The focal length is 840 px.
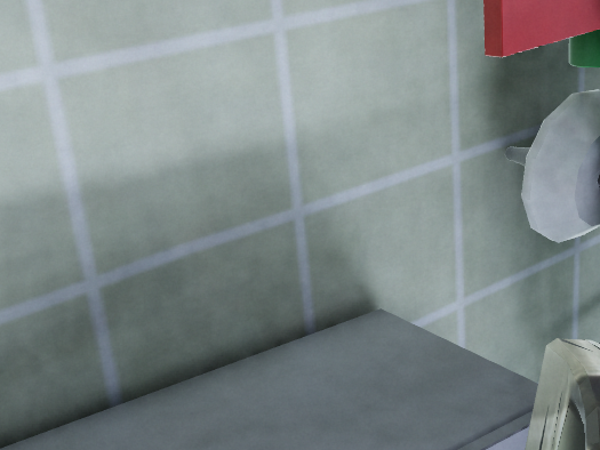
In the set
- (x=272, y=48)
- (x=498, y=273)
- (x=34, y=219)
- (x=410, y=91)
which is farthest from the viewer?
(x=498, y=273)

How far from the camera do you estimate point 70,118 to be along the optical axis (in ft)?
0.472

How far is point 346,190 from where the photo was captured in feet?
0.607

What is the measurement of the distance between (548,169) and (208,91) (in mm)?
77

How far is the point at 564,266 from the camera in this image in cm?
24.1

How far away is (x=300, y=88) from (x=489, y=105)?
5.8 cm

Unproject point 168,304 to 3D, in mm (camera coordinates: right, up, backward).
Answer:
(-26, -16, -165)

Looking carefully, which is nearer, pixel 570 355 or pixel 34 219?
pixel 570 355

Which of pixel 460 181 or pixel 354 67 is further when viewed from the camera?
pixel 460 181

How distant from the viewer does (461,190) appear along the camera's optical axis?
207 millimetres

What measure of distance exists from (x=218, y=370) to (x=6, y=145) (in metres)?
0.063

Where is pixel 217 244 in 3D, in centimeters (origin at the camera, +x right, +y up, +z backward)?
(-1.6, -0.4, -16.8)

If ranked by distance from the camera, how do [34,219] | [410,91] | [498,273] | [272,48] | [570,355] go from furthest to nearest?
[498,273], [410,91], [272,48], [34,219], [570,355]

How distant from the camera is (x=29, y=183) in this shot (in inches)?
5.61

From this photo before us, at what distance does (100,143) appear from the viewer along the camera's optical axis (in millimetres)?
148

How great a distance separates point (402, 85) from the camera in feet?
0.615

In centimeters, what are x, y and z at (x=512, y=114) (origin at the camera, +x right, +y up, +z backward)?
(5.3, 2.8, -21.2)

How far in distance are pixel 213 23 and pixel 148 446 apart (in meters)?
0.077

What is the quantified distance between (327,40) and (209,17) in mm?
28

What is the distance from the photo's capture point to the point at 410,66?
0.187 m

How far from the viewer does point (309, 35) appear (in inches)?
6.66

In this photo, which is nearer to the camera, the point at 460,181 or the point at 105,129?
the point at 105,129

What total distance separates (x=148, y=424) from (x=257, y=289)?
3.7 centimetres
